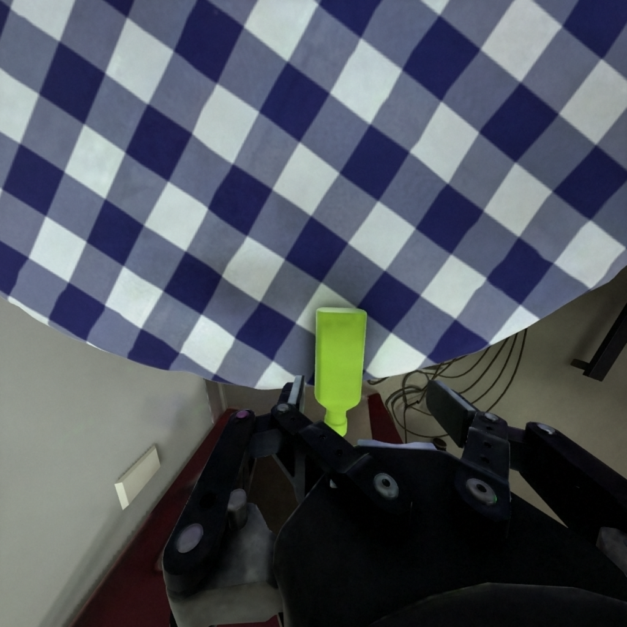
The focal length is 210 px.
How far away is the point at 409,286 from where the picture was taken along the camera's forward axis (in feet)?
0.62

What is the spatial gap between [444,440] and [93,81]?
145.7 centimetres

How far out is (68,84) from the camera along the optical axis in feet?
0.55

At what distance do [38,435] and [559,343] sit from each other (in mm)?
1725

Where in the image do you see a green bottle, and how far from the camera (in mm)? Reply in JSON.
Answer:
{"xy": [335, 391], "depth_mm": 176}

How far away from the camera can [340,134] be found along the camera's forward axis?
0.17 m

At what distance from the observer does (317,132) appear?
0.559 ft

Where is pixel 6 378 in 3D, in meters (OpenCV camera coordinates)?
(-0.513, 0.109, 0.346)

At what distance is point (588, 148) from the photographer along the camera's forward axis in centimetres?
16.8

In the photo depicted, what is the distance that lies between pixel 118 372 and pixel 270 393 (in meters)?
0.61

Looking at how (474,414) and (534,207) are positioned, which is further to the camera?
(534,207)

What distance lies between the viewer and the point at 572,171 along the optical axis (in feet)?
0.56

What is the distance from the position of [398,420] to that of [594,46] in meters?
1.16

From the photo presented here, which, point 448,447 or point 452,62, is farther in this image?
point 448,447

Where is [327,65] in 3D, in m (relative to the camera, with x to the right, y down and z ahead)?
(0.011, -0.195, 0.163)

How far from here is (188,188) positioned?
17.9 cm

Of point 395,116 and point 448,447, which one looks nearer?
point 395,116

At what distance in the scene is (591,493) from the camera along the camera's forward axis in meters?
0.07
